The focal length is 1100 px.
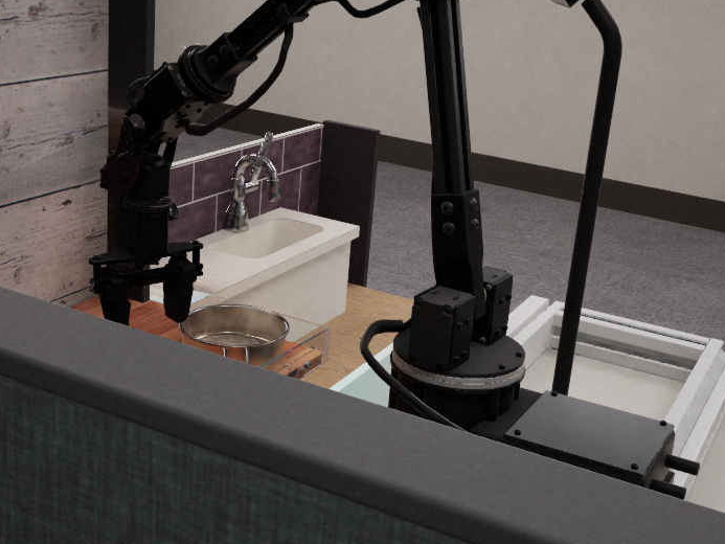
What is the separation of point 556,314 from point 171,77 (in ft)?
1.792

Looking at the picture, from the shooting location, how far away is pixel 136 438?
1.478 ft

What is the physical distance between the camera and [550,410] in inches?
30.29

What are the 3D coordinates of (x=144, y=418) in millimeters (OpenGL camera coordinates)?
(-87, -59, -441)

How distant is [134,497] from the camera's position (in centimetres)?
46.0

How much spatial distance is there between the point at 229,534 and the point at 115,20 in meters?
0.707

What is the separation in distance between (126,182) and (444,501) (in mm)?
567

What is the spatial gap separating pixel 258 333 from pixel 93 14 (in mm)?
332

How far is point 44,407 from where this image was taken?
47.2cm

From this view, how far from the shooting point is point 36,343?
0.480 m

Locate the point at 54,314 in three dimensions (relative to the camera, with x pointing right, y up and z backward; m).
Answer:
(-0.142, -0.020, -0.512)

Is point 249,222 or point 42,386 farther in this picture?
point 249,222

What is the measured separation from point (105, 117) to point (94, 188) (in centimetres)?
7.0

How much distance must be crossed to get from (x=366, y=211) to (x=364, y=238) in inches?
1.49

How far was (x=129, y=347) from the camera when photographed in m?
0.484

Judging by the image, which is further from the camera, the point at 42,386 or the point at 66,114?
the point at 66,114

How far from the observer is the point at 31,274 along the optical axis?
3.365ft

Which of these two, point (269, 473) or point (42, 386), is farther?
point (42, 386)

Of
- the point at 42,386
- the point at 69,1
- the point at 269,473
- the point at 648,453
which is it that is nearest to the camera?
the point at 269,473

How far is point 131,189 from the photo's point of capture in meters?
0.889

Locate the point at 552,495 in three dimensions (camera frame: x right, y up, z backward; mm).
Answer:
(68, -80, -393)

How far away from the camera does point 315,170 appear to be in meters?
1.533

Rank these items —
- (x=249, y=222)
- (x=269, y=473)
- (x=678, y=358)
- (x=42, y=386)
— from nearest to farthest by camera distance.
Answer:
(x=269, y=473) < (x=42, y=386) < (x=678, y=358) < (x=249, y=222)
